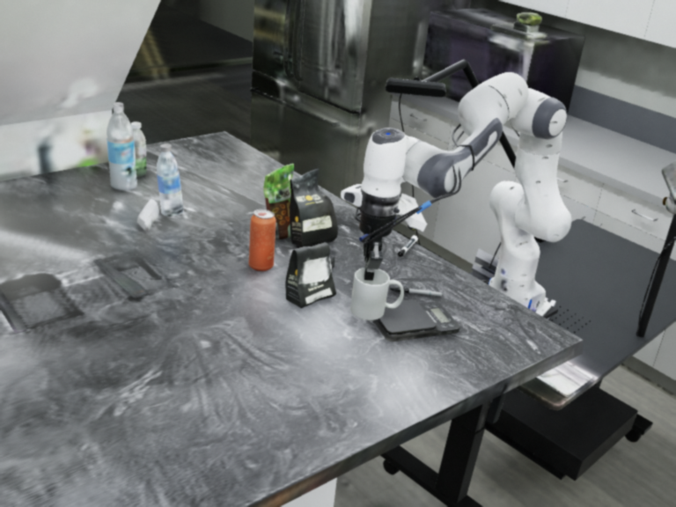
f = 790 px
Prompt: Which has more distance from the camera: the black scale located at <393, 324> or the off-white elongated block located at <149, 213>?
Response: the off-white elongated block

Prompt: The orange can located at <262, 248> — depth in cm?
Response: about 205 cm

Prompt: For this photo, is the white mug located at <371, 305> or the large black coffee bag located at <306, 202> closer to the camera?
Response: the white mug

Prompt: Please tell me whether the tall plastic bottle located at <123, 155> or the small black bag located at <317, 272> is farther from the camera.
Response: the tall plastic bottle

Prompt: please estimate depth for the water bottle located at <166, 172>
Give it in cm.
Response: about 227 cm

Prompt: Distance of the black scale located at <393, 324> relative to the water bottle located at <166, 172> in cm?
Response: about 84 cm

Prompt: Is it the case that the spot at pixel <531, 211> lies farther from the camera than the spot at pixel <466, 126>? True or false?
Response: true

